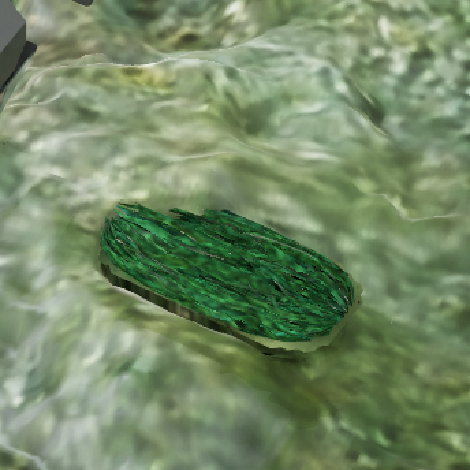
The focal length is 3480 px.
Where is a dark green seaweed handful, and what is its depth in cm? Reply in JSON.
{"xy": [260, 291], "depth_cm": 140.9}
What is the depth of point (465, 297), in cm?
147.3
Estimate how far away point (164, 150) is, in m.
1.458
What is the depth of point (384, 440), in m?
1.404
